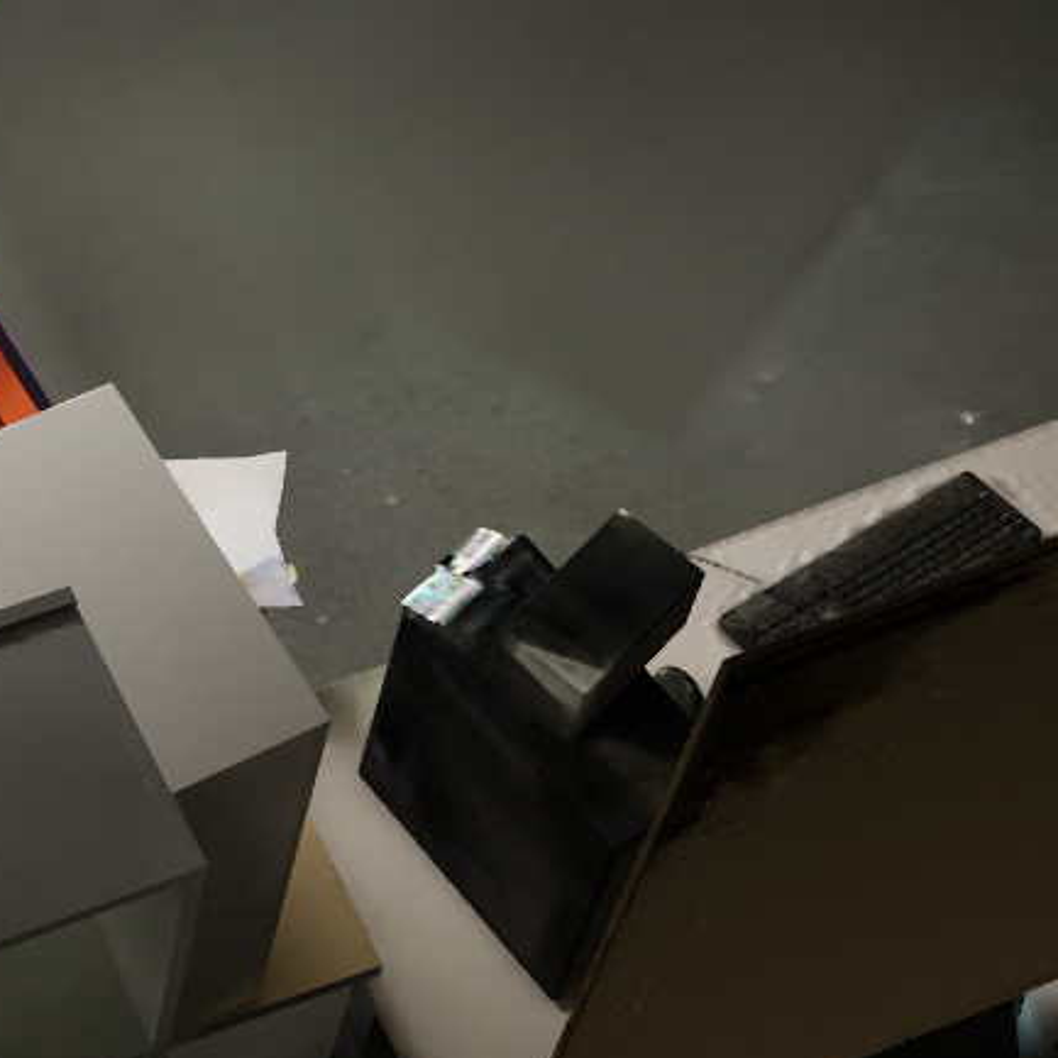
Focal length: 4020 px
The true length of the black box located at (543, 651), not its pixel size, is 0.9 ft.
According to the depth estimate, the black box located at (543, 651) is 15.2 ft from the camera.
